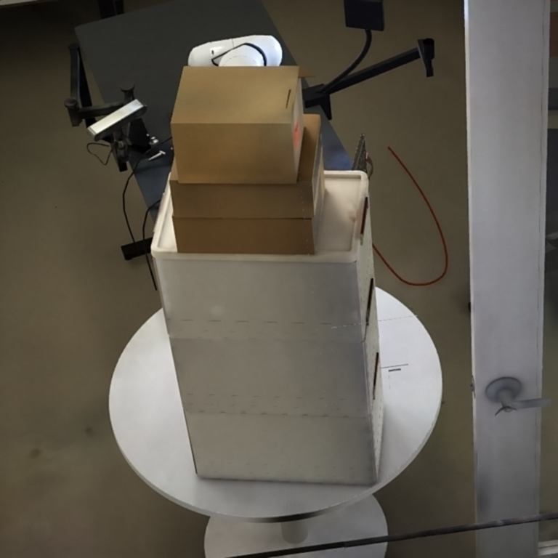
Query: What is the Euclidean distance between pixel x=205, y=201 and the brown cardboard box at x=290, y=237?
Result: 0.7ft
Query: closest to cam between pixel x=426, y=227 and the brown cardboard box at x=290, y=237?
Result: the brown cardboard box at x=290, y=237
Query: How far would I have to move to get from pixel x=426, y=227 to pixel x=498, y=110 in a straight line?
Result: 8.2ft
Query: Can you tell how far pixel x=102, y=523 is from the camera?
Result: 17.4ft
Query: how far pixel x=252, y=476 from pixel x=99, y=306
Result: 5.6ft
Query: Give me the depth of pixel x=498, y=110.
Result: 11.9ft
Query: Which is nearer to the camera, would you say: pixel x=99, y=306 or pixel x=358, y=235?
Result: pixel x=358, y=235
